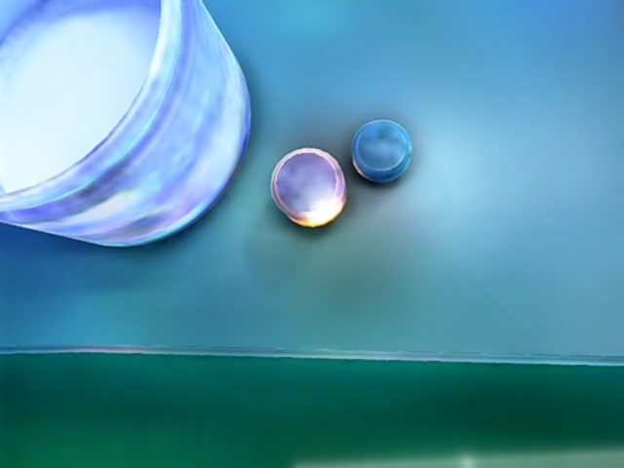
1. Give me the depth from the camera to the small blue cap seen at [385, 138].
22.7 centimeters
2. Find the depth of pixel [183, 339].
24.2 centimeters
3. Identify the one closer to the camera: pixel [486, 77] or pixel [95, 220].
Pixel [95, 220]
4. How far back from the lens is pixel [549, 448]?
21.5 centimeters
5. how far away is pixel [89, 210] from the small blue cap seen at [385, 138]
12.1 centimeters
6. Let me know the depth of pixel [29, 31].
24.2 centimeters
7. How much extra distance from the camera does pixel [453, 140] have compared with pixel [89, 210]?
5.6 centimeters
